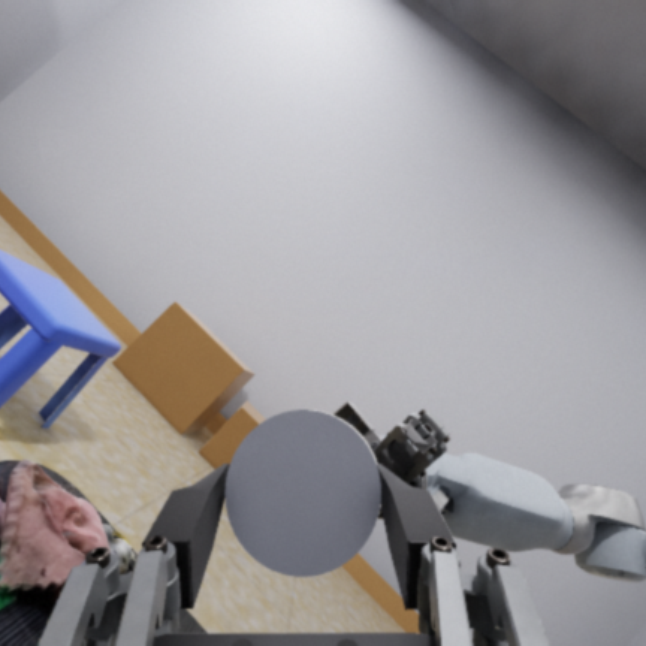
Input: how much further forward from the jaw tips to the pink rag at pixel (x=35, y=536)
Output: approx. 126mm
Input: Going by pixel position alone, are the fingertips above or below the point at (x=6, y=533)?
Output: above
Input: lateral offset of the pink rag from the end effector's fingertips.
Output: 198mm to the left
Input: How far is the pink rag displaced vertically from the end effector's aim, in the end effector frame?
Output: 117mm down
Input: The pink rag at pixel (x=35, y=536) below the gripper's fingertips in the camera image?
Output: yes
